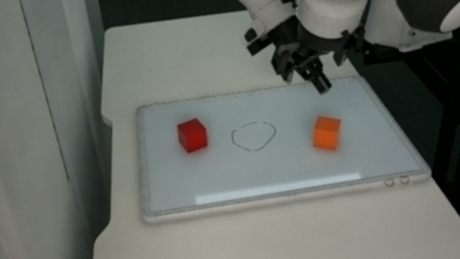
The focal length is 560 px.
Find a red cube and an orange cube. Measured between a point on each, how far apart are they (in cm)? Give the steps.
Red cube: pixel (191, 140), depth ≈ 122.5 cm
Orange cube: pixel (331, 132), depth ≈ 118.9 cm
Offset across the image ≈ 29.9 cm
Depth offset = 122.5 - 118.9 = 3.6 cm
Distance = √(offset across the image² + depth offset²) = √(29.9² + 3.6²) = 30.1 cm
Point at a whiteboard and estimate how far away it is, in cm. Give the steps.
Position in the image: (252, 164)
Edge pixels: (138, 165), (401, 130)
Size in pixels = √((401 - 138)² + (165 - 130)²) = 265 px
Actual size ≈ 59.0 cm
Distance from the camera = focal length × actual size / size in pixels = 560 × 59.0 / 265 = 124.7 cm
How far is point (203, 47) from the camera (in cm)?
168.2
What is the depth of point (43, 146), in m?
0.965
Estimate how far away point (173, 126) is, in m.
1.333
